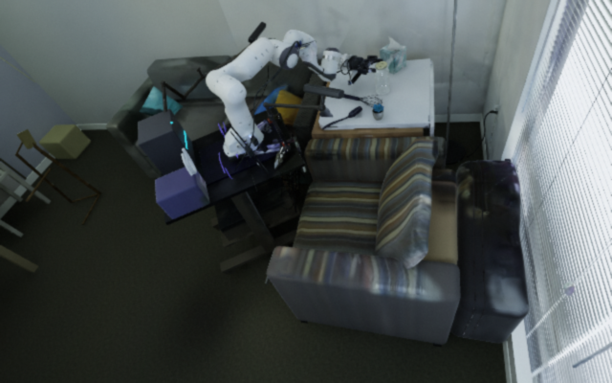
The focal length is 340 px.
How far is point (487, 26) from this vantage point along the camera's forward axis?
6.755ft

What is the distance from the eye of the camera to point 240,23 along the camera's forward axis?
7.951ft

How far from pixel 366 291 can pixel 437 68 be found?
1.730m

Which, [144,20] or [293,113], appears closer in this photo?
[293,113]

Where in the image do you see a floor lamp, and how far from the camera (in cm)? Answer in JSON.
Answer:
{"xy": [455, 146], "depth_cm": 246.0}

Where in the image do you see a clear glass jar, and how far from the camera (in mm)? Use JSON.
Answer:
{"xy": [384, 78], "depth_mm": 1888}

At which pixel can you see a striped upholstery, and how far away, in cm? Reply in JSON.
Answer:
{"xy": [396, 232], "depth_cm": 141.8}

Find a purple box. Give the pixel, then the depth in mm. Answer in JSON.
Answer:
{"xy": [177, 189], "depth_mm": 1545}

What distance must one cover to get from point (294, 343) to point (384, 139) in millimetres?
1227

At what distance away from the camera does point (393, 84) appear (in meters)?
2.013

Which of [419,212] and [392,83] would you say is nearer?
[419,212]

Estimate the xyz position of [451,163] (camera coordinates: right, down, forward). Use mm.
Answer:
(1035, -200, 2395)

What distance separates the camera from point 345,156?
6.093 feet

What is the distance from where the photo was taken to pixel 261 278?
2177 millimetres

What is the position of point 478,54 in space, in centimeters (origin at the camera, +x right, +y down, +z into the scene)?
(112.6, -89.5, 220.2)

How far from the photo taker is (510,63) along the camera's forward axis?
5.799 feet

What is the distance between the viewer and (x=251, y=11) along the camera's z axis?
2332 millimetres

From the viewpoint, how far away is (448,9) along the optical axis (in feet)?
6.672

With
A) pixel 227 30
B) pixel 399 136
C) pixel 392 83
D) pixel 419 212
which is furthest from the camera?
pixel 227 30

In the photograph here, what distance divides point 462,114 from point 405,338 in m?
1.723

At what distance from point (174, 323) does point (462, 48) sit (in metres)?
2.546
